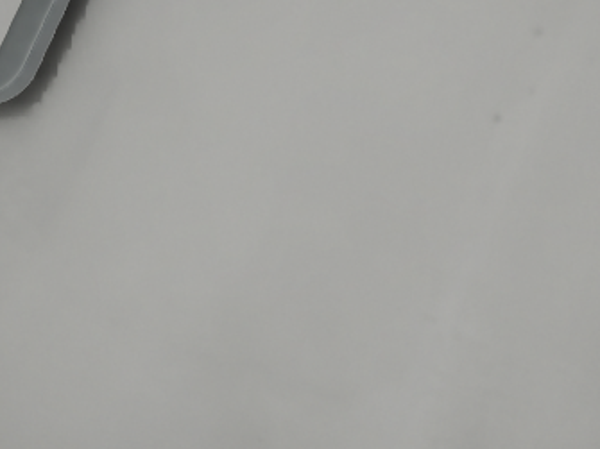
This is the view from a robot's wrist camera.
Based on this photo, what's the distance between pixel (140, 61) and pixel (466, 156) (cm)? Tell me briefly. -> As the crow flies, pixel (140, 61) to pixel (466, 156) is 7.8 cm.
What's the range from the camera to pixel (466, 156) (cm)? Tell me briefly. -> Pixel (466, 156) is at a depth of 29.0 cm.
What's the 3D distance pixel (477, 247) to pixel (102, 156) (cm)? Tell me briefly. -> distance from pixel (477, 247) to pixel (102, 156) is roughly 8.8 cm
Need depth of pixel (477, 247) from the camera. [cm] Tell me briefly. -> The z-distance from the camera to pixel (477, 247) is 28.9 cm.
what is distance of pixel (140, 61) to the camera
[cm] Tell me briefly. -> Measured from the camera, pixel (140, 61) is 29.7 cm away.
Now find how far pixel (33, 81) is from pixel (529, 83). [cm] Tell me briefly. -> The straight-line distance between pixel (529, 83) and pixel (33, 81) is 11.4 cm.
